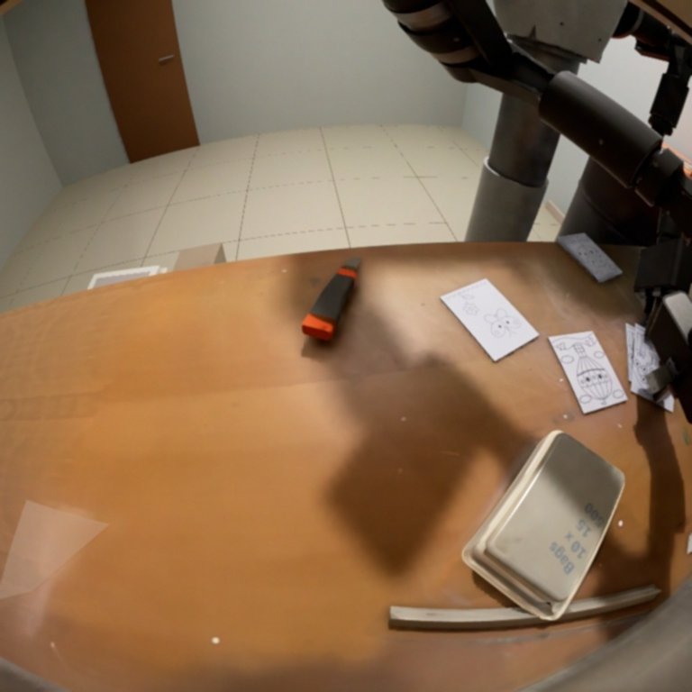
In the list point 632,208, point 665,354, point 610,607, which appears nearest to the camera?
point 610,607

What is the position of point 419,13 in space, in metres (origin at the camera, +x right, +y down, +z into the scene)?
(0.060, -0.271, 0.187)

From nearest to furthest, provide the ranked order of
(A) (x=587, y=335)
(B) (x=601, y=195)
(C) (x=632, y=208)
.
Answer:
(A) (x=587, y=335)
(C) (x=632, y=208)
(B) (x=601, y=195)

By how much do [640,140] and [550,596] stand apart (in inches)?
15.19

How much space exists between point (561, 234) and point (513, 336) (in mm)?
1273

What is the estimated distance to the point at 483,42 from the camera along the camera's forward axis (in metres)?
0.20

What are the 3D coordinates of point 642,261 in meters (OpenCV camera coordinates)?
(0.507, -0.144, 0.429)

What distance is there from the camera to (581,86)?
18.3 cm

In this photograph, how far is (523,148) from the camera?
0.62m

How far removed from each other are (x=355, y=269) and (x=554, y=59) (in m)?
0.61

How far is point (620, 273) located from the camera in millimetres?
515

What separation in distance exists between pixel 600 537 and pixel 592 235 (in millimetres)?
1300

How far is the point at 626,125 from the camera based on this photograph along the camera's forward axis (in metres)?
0.17

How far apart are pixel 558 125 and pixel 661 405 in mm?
417

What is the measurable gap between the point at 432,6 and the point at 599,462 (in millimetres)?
452

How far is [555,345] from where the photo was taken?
0.42 metres

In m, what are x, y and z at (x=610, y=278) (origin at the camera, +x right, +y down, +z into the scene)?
(0.494, -0.125, 0.511)

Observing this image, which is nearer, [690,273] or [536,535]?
[536,535]

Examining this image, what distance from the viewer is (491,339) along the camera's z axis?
42.7 centimetres

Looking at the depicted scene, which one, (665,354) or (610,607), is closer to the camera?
(610,607)

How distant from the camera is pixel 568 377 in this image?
39.1 centimetres

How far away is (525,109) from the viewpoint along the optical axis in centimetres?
55.3
